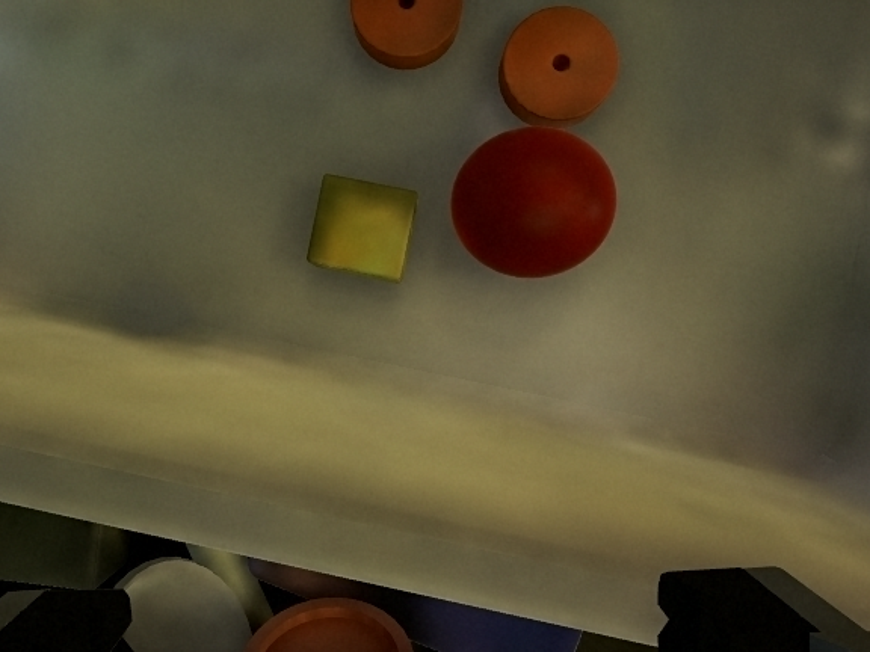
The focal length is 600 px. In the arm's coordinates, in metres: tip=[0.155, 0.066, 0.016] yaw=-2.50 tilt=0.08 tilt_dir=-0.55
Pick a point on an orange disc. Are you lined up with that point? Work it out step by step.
Orange disc: pixel (577, 68)
Going straight down, the gripper lands at: (398, 561)
Offset right in the picture ≈ 0.058 m
Offset up in the picture ≈ 0.120 m
Picture right, in the arm's axes = (cos(yaw), sin(yaw)) = (cos(-2.50), sin(-2.50)) = (-0.801, -0.598)
Picture up, in the arm's axes = (-sin(yaw), cos(yaw)) = (0.598, -0.801)
Move = offset right · picture right + offset up · picture up = 0.058 · (-0.801, -0.598) + 0.120 · (0.598, -0.801) = (0.025, -0.131) m
New position = tip + move = (0.155, 0.066) + (0.025, -0.131) = (0.180, -0.065) m
Distance to move = √(0.025² + (-0.131)²) = 0.133 m
Lined up (within 0.02 m)? 0.133 ≥ 0.02, so no
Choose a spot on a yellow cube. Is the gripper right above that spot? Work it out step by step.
Yellow cube: pixel (382, 218)
Going straight down, the gripper lands at: (398, 561)
Offset right in the picture ≈ -0.004 m
Offset up in the picture ≈ 0.074 m
Picture right, in the arm's axes = (cos(yaw), sin(yaw)) = (cos(-2.50), sin(-2.50)) = (-0.801, -0.598)
Picture up, in the arm's axes = (-sin(yaw), cos(yaw)) = (0.598, -0.801)
Move = offset right · picture right + offset up · picture up = -0.004 · (-0.801, -0.598) + 0.074 · (0.598, -0.801) = (0.047, -0.057) m
New position = tip + move = (0.155, 0.066) + (0.047, -0.057) = (0.202, 0.009) m
Distance to move = √(0.047² + (-0.057)²) = 0.074 m
Lined up (within 0.02 m)? 0.074 ≥ 0.02, so no
